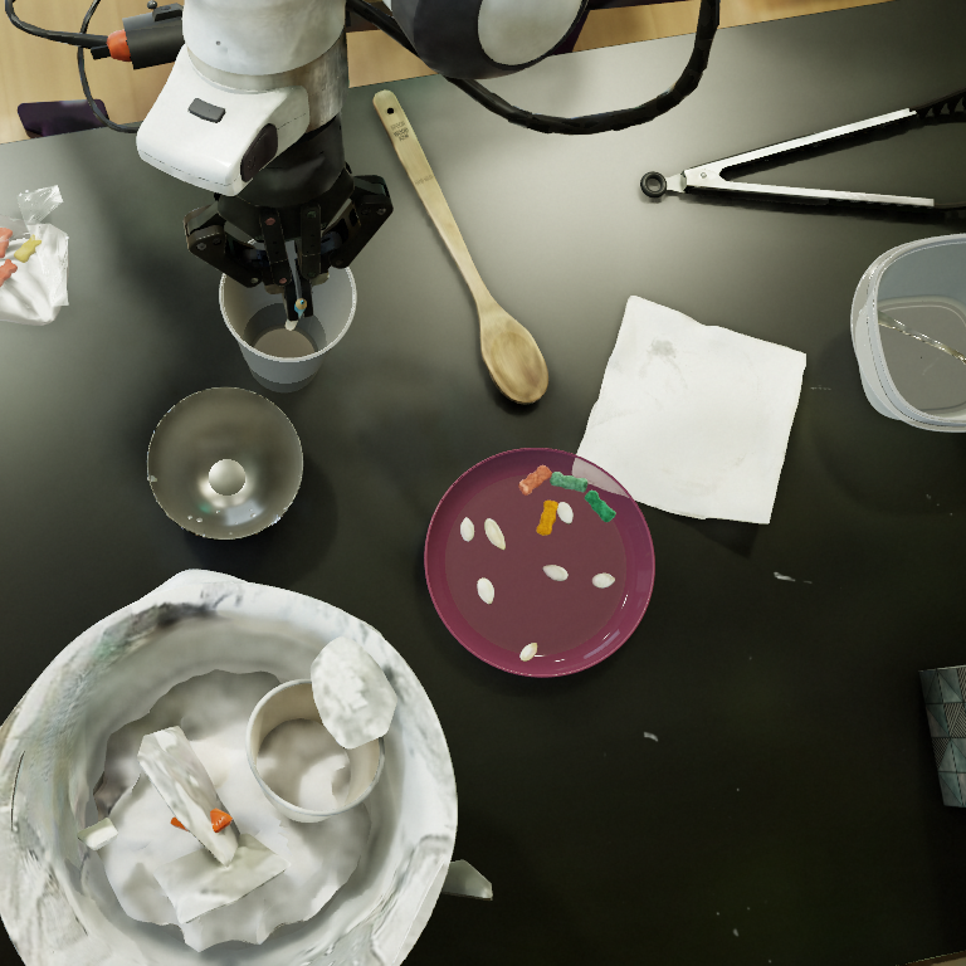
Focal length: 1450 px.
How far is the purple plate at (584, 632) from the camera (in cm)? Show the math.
True size ≈ 18.8 cm
Edge pixels: (456, 479), (622, 645)
Size in pixels = √((622 − 456)² + (645 − 479)²) = 235 px
Depth = focal length × true size ÷ size in pixels = 1450 × 18.8 ÷ 235 = 116.0 cm
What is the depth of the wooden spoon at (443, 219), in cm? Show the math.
True size ≈ 30.1 cm
Edge pixels: (379, 91), (534, 401)
Size in pixels = √((534 − 379)² + (401 − 91)²) = 347 px
Depth = focal length × true size ÷ size in pixels = 1450 × 30.1 ÷ 347 = 125.8 cm
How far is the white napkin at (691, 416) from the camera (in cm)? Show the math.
True size ≈ 15.9 cm
Edge pixels: (601, 386), (785, 448)
Size in pixels = √((785 − 601)² + (448 − 386)²) = 194 px
Depth = focal length × true size ÷ size in pixels = 1450 × 15.9 ÷ 194 = 118.8 cm
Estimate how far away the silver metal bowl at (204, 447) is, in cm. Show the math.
True size ≈ 12.2 cm
Edge pixels: (147, 464), (303, 464)
Size in pixels = 303 − 147 = 156 px
Depth = focal length × true size ÷ size in pixels = 1450 × 12.2 ÷ 156 = 113.4 cm
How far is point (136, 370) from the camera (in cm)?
119.8
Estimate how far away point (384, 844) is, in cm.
94.2
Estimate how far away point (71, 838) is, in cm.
94.3
